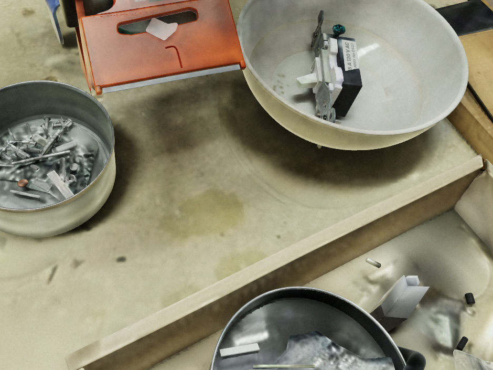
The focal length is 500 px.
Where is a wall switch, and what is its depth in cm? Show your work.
Pixel: (338, 59)
Edge pixels: (317, 114), (345, 37)
Apparent size = √((345 - 317)² + (114 - 37)²) = 82 px
Real size ≈ 5.6 cm
Distance = focal length · real size / apparent size = 500 · 5.6 / 82 = 34.1 cm
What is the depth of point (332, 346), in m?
0.213
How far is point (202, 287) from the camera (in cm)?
26.3
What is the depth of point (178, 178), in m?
0.299
